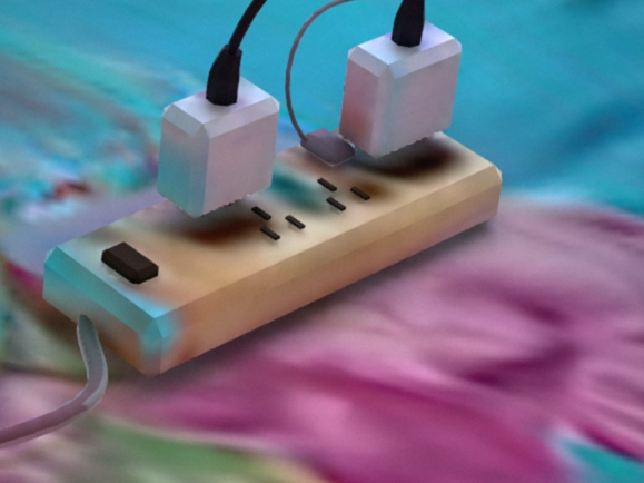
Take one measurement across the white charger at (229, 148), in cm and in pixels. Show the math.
Real span ≈ 4.2 cm
Edges: (160, 142), (274, 152)
Span in pixels = √((274 - 160)² + (152 - 142)²) = 114 px
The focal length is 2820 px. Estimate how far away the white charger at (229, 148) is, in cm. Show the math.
Distance = focal length · real span / span in pixels = 2820 · 4.2 / 114 = 103.9 cm
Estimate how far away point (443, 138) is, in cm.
104.8
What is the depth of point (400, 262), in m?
1.022
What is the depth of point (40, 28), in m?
1.113
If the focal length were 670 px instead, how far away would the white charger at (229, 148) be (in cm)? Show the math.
Distance = focal length · real span / span in pixels = 670 · 4.2 / 114 = 24.7 cm
